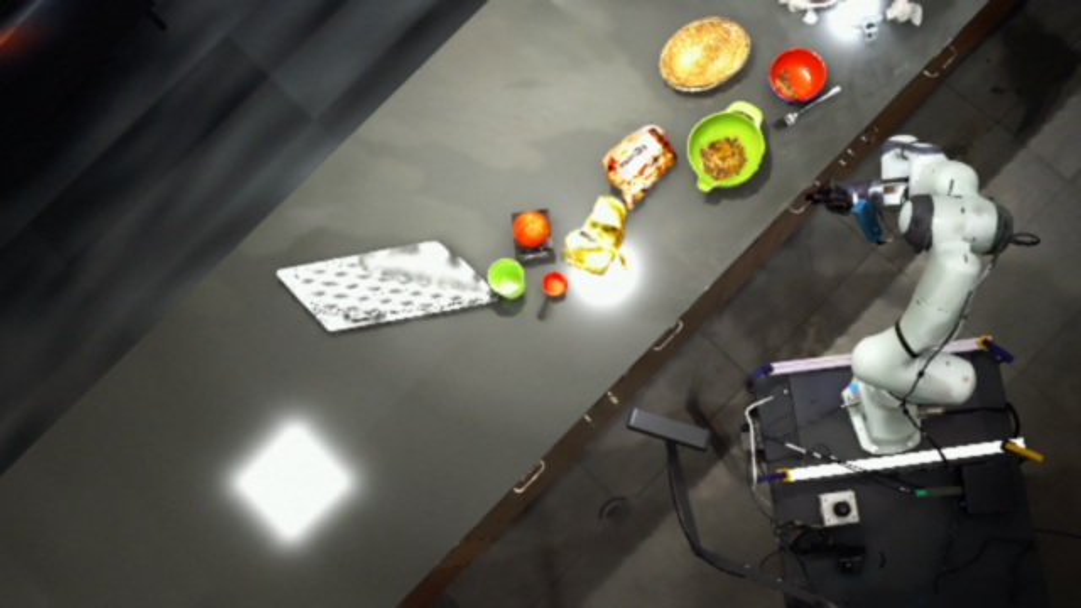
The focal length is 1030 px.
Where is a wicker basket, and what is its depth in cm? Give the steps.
Pixel: (693, 66)
Endpoints: (689, 23), (717, 80)
Size in pixels = sqrt((717 - 689)^2 + (80 - 23)^2) = 64 px
Physical size: about 16.2 cm
Distance from the camera = focal length * physical size / size in pixels = 1030 * 16.2 / 64 = 260.7 cm
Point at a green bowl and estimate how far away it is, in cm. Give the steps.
Pixel: (718, 124)
Endpoints: (689, 160), (761, 134)
Size in pixels = sqrt((761 - 689)^2 + (160 - 134)^2) = 77 px
Physical size: about 18.7 cm
Distance from the camera = focal length * physical size / size in pixels = 1030 * 18.7 / 77 = 250.1 cm
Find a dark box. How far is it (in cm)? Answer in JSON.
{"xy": [527, 235], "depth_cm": 252.8}
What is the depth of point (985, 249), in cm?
205.6
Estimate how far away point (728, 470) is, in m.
3.370
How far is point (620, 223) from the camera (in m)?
2.561
